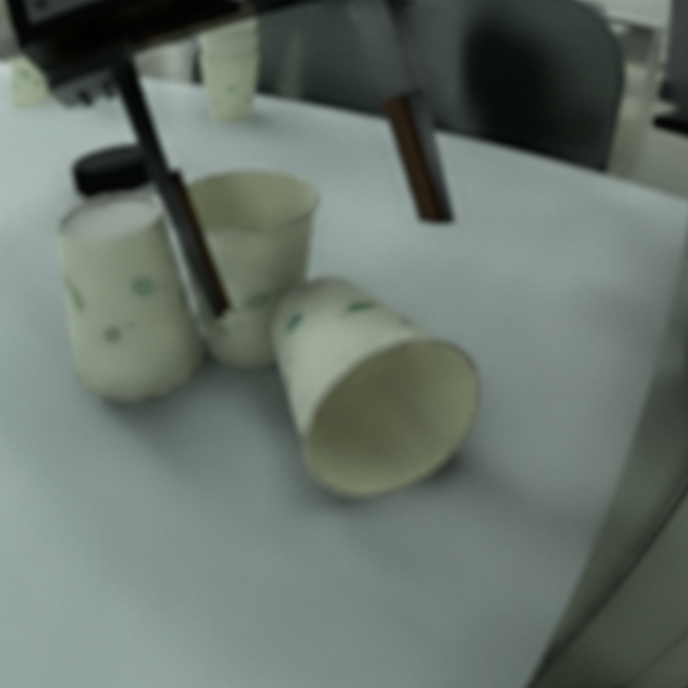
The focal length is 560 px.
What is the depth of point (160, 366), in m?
0.253
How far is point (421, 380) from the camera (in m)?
0.244
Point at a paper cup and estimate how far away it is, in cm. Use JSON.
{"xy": [341, 368], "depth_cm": 18.5}
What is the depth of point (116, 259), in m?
0.225
